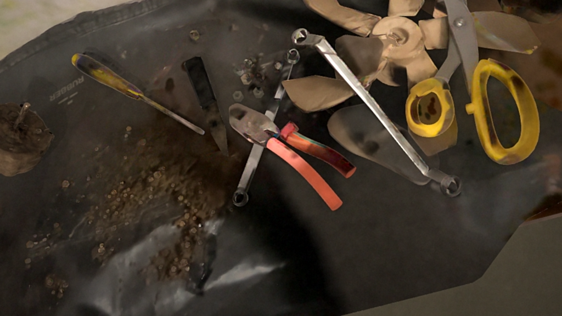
> Tell me the distance from the viewpoint to the long silver wrench at [440, 176]. (in cm)
About 43cm from the camera.
> How far into the scene is the orange handled pliers at [244, 119], counting from the camera? (in cm)
The depth is 51cm.
> Which of these two is further from the camera: the yellow handled scissors at [459, 40], the ring wrench at [279, 95]?
It would be the ring wrench.
> Tell me how far into the scene pixel [405, 164] sits, measured from the camera. (in cm)
45cm from the camera.
